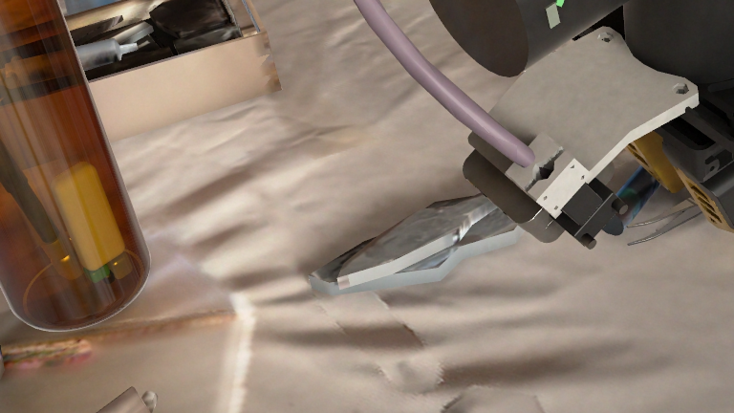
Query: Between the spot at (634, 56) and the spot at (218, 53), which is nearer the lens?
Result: the spot at (634, 56)
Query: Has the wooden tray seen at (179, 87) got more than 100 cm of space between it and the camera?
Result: no
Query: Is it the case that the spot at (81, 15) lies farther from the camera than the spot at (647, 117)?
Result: yes
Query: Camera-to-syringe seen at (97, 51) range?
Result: about 65.5 cm
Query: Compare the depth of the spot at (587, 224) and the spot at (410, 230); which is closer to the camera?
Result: the spot at (587, 224)
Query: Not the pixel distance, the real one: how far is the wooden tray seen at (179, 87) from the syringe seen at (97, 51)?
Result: about 5.2 cm
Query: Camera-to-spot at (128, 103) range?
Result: about 64.3 cm
